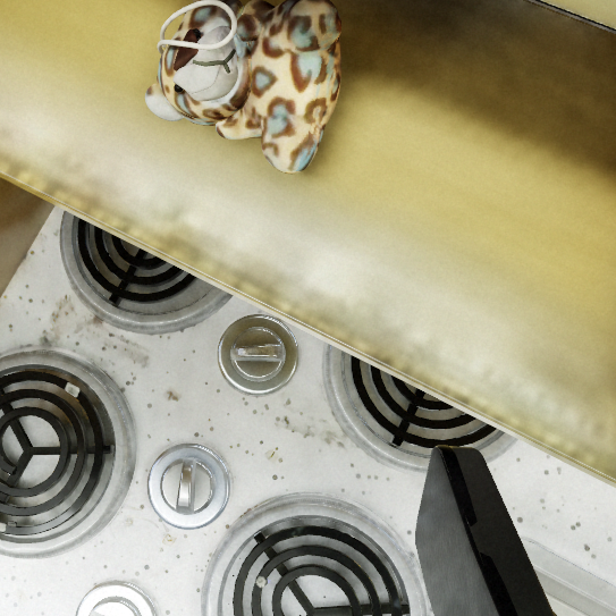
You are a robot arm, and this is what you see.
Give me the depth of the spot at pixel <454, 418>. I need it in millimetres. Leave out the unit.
452
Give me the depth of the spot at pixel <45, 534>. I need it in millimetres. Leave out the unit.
429
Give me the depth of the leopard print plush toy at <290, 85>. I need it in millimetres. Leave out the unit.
211
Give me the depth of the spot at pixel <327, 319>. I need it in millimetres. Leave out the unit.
223
